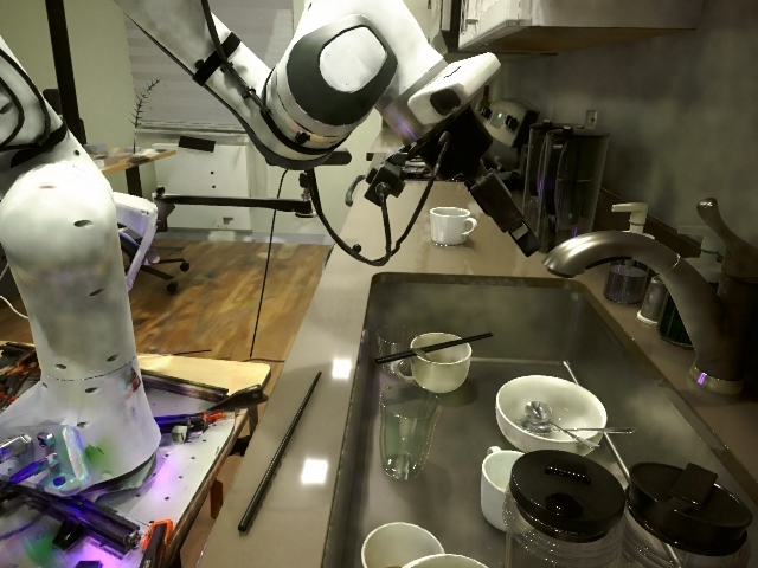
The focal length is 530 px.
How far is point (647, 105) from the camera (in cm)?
108.7
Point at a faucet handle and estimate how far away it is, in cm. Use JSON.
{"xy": [737, 251], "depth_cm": 58.8}
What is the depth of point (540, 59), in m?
1.967
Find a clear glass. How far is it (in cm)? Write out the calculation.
Position in the image: (402, 450)
Endpoints: (410, 383), (410, 479)
Size in the image = 479 - 383 = 96 px
True size ~ 13.3 cm
Depth = focal length * true size / size in the image = 530 * 13.3 / 96 = 73.4 cm
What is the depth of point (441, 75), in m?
0.527
